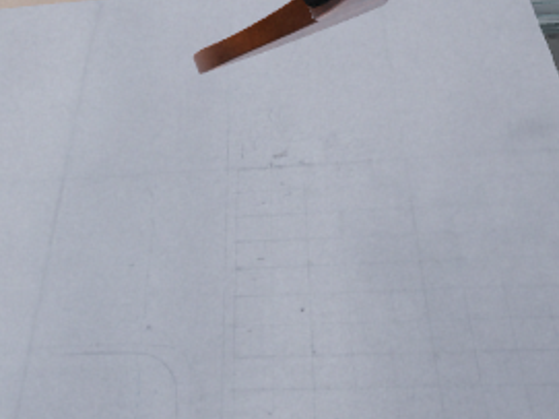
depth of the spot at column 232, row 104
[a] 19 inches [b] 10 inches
a
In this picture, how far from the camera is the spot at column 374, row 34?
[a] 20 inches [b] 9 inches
a
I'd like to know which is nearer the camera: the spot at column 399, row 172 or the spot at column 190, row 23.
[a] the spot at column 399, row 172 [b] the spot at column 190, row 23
a
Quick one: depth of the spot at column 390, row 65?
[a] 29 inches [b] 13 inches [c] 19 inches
c
